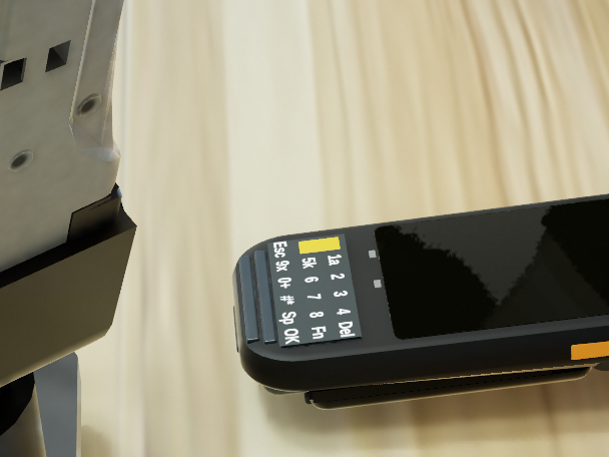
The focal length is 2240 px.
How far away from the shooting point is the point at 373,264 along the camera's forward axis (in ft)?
2.29

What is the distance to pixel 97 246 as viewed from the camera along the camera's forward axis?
493 mm

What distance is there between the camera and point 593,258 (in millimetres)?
688

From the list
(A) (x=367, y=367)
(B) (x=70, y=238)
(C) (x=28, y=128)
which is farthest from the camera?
(A) (x=367, y=367)

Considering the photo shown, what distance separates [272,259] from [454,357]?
74 mm

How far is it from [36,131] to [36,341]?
0.08 metres

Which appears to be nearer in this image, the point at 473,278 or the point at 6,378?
the point at 6,378

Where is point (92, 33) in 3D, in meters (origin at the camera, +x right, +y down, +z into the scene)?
(-0.041, -0.038, 0.437)

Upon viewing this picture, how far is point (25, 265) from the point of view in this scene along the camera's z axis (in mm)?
485

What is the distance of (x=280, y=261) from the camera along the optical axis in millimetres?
702

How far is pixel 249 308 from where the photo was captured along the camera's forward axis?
2.238 ft

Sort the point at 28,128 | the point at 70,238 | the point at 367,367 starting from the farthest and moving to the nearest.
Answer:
the point at 367,367 → the point at 70,238 → the point at 28,128

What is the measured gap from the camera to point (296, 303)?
2.237ft

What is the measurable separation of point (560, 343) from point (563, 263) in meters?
0.04

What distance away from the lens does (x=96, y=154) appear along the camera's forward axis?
0.47 m

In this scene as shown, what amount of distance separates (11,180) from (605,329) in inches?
10.05

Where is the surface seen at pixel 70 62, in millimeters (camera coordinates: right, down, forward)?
(-46, -32, 437)

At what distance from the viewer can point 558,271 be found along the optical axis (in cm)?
68.4

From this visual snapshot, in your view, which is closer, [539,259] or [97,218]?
[97,218]

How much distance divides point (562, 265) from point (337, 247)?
0.07 metres

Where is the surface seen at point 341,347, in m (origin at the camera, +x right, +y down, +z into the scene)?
(0.011, 0.035, 0.662)

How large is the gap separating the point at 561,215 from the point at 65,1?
318mm

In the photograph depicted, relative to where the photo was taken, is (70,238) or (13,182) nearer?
(13,182)
